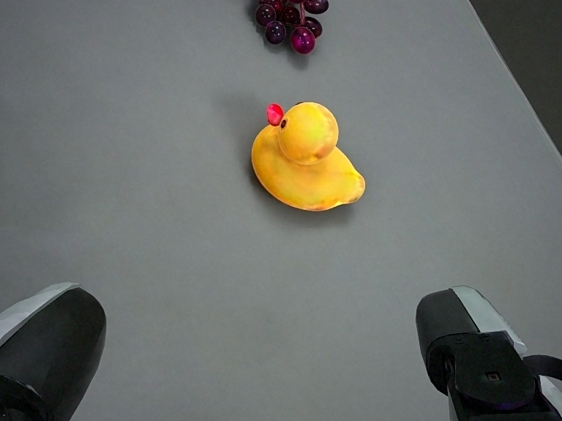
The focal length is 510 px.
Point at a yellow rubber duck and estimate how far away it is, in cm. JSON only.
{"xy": [309, 173], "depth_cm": 34.7}
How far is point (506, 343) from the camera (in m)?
0.116
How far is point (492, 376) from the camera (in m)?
0.107
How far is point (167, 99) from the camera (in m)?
0.361
